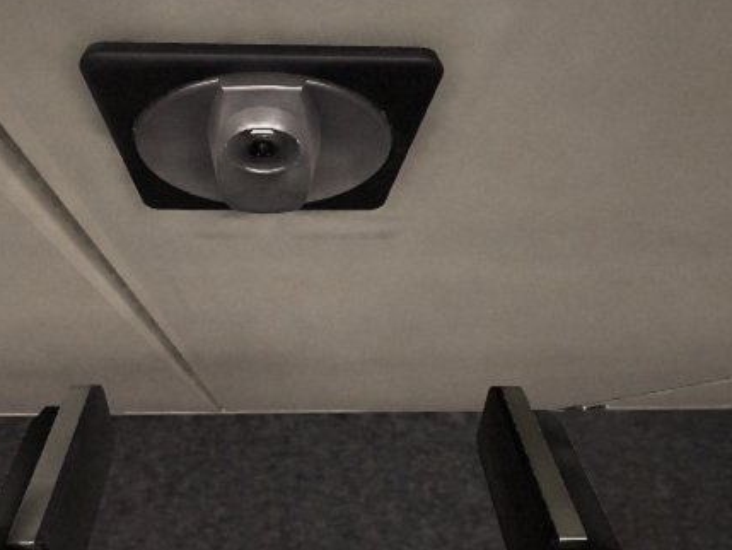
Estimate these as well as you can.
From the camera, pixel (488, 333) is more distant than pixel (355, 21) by 34 centimeters.
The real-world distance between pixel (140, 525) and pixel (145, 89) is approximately 106 centimeters.
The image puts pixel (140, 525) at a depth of 102 centimeters.
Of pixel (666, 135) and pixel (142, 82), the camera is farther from pixel (666, 135).
